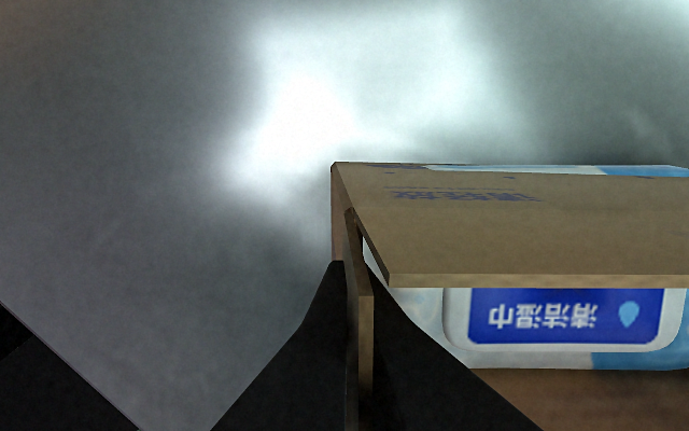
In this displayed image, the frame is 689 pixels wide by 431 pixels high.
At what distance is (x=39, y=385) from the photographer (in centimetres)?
71.8

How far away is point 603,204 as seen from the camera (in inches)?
4.44

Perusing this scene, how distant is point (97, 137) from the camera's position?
0.632 ft

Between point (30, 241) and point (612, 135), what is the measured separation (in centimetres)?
27.4

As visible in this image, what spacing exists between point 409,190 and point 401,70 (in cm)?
9.0

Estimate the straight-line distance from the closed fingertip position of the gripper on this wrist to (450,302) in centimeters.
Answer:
8.0

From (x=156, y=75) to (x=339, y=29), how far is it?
3.19 inches

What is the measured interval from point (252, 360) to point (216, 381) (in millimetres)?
21

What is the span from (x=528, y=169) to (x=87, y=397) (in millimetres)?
808

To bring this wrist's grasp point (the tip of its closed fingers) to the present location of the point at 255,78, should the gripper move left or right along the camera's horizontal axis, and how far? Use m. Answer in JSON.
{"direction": "left", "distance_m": 0.039}

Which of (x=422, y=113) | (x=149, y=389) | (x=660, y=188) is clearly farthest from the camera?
(x=149, y=389)

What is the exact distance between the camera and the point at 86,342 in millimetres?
213

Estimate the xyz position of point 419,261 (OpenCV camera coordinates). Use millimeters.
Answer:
(11, 7, 64)

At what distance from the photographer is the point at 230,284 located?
21.1 cm

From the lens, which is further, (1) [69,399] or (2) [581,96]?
(1) [69,399]

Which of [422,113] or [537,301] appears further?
[422,113]

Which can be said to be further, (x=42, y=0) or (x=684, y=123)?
(x=684, y=123)

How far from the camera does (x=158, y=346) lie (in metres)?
0.216

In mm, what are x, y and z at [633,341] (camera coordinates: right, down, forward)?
(120, 52, 183)

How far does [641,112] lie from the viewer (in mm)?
207

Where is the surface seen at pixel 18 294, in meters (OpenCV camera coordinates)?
(-0.152, 0.037, 0.205)

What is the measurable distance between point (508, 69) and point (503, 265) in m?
0.162

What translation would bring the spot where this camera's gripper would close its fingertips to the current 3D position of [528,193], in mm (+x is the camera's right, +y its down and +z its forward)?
(52, -23, 14)

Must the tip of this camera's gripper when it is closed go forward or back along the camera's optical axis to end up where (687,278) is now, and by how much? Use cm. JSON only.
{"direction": "back", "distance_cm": 5.1}

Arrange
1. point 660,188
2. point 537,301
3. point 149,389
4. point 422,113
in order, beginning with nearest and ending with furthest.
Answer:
point 660,188, point 537,301, point 422,113, point 149,389

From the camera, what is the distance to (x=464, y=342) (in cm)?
18.2

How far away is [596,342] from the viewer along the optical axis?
0.184 metres
